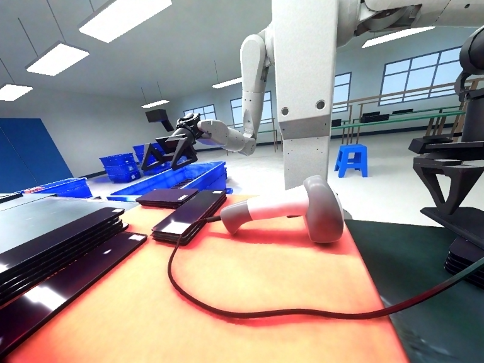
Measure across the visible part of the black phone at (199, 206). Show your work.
Actual size ≈ 16.6 cm
Edge pixels: (162, 234), (222, 189)
Size in the image = √((222 - 162)² + (234 - 189)²) = 75 px
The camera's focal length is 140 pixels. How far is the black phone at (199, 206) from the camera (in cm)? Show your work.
Distance from the camera = focal length · actual size / size in the image = 140 · 16.6 / 75 = 31.0 cm
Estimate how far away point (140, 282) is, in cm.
18.7
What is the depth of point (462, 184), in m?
0.183
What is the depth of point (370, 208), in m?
1.541
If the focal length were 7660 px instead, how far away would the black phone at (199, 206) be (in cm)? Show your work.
Distance from the camera = focal length · actual size / size in the image = 7660 · 16.6 / 75 = 1695.4 cm
